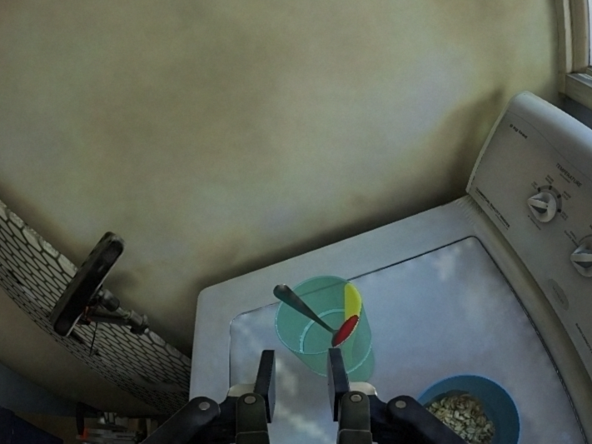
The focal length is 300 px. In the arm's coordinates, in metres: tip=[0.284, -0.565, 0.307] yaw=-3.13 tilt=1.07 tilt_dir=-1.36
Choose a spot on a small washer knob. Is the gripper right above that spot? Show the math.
Small washer knob: at (583, 264)
Spot straight below the gripper: (364, 421)
Error right in the image ≈ 0.288 m
Error up in the image ≈ 0.079 m
Image right, in the arm's axes = (cos(yaw), sin(yaw)) = (cos(-3.13), sin(-3.13)) = (-1.000, -0.012)
Image up, in the arm's axes = (-sin(yaw), cos(yaw)) = (0.012, -1.000)
Move = error right · image right + error up · image up = 0.288 · (-1.000, -0.012) + 0.079 · (0.012, -1.000) = (-0.287, -0.082) m
Target = tip + move = (0.284, -0.565) + (-0.287, -0.082) = (-0.003, -0.647) m
Distance to move = √((-0.287)² + (-0.082)²) = 0.298 m
Lined up (within 0.02 m)? 0.298 ≥ 0.02, so no
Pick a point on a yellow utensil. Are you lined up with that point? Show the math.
Yellow utensil: at (354, 304)
Spot straight below the gripper: (364, 421)
Error right in the image ≈ 0.025 m (measured parallel to the ground, though from here the point appears left of the landing spot)
Error up in the image ≈ 0.070 m
Image right, in the arm's axes = (cos(yaw), sin(yaw)) = (cos(-3.13), sin(-3.13)) = (-1.000, -0.012)
Image up, in the arm's axes = (-sin(yaw), cos(yaw)) = (0.012, -1.000)
Move = error right · image right + error up · image up = 0.025 · (-1.000, -0.012) + 0.070 · (0.012, -1.000) = (-0.024, -0.070) m
Target = tip + move = (0.284, -0.565) + (-0.024, -0.070) = (0.260, -0.635) m
Distance to move = √((-0.024)² + (-0.070)²) = 0.074 m
Lined up (within 0.02 m)? 0.074 ≥ 0.02, so no
